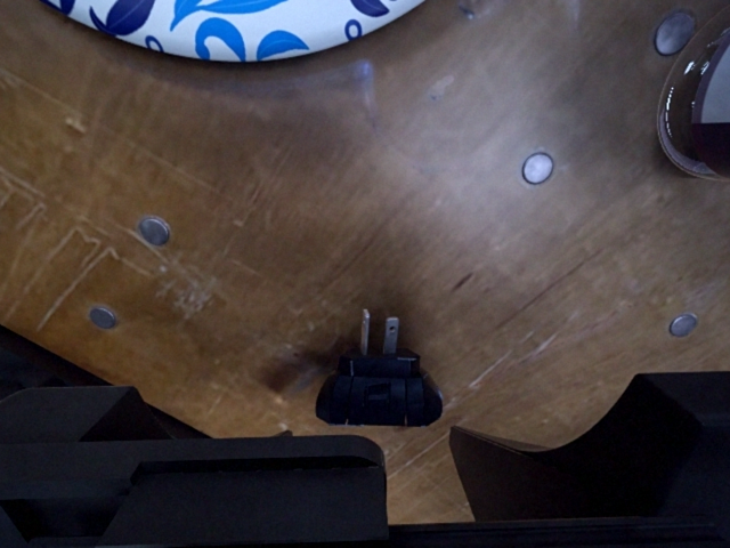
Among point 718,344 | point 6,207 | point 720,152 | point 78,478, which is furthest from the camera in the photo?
point 718,344

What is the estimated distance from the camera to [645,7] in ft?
0.387

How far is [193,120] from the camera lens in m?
0.135

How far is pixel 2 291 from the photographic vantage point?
169 millimetres

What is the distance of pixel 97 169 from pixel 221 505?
0.167 metres

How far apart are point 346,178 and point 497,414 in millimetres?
171

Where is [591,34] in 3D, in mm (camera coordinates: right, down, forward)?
(86, -91, 121)

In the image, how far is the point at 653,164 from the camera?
0.140m

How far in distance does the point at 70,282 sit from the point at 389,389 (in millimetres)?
174

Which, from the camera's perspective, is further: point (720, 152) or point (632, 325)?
point (632, 325)

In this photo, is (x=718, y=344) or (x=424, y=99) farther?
(x=718, y=344)

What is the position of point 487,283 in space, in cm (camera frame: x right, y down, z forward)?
(6.3, 0.5, 16.4)

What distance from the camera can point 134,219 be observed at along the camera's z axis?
0.501 feet

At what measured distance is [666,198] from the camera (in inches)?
5.74

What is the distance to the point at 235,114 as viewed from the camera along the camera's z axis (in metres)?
0.134

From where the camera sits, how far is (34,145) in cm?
14.0

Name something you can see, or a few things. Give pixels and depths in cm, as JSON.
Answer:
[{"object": "black power adapter", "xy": [386, 381], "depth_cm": 15.7}]

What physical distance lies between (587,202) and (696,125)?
1.65 inches
